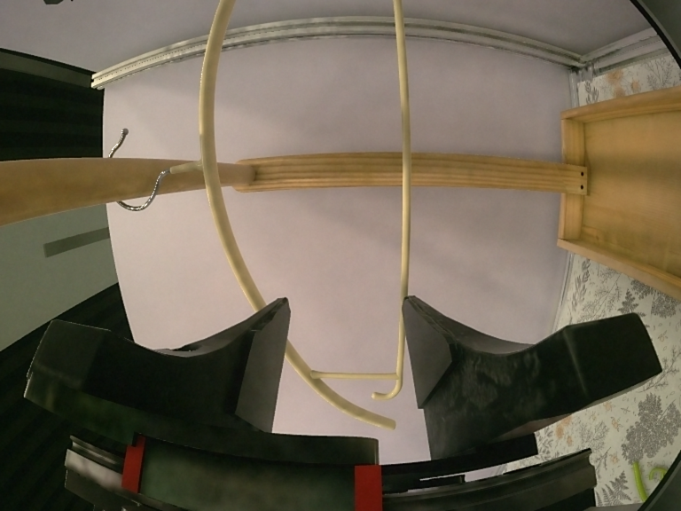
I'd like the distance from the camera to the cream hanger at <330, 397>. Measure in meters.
The camera is 0.213 m from the cream hanger at <330, 397>.

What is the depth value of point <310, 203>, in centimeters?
Point <310, 203> sits about 48.4 cm away.

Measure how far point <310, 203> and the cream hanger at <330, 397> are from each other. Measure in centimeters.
approx 33.5 cm

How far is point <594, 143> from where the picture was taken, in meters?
Approximately 0.353 m.

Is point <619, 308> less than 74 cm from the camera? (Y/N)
Y

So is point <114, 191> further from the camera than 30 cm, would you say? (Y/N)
N

